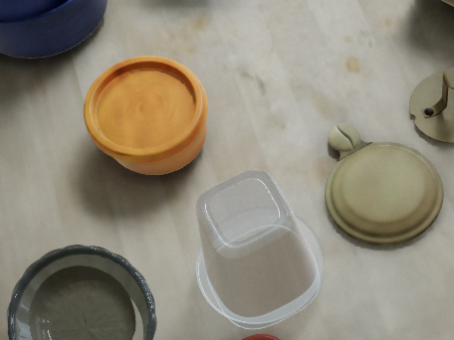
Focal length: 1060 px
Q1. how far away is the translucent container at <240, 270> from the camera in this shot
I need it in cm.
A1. 58.0

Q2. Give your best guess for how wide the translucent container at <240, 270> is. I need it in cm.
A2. 7.4

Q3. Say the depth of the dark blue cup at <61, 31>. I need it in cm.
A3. 71.6

